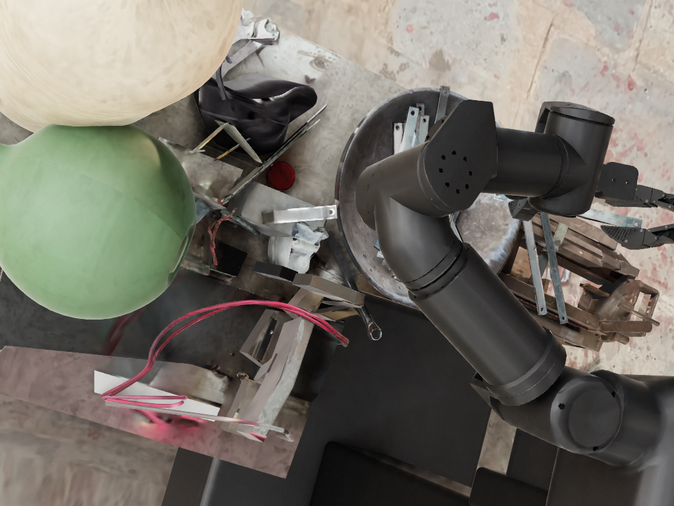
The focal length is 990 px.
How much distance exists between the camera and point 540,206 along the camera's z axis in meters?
1.17

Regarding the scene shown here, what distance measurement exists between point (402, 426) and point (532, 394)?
97.8cm

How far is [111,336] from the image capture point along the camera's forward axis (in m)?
1.40

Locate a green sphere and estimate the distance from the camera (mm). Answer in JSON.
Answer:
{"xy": [73, 213], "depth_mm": 1135}

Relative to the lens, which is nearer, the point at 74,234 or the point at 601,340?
the point at 74,234

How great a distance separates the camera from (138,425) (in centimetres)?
141.0

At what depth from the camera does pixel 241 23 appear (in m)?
1.48

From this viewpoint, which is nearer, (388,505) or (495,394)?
(495,394)

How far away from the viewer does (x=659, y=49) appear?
2.71 meters

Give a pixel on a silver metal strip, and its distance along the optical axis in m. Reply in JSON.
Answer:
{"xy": [561, 307], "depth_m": 1.701}

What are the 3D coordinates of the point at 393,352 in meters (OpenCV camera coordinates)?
(0.115, 0.199, 1.994)

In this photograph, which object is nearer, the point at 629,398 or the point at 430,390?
the point at 629,398

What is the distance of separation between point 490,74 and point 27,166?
155.4cm

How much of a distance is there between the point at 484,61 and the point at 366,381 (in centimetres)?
94.1

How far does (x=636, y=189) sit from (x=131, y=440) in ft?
3.87

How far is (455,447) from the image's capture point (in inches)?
80.91

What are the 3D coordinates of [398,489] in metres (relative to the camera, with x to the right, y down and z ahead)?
(0.102, 0.394, 1.648)

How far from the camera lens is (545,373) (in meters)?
1.04

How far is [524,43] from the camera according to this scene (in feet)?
8.28

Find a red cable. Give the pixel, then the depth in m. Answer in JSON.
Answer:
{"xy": [112, 397], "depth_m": 1.369}
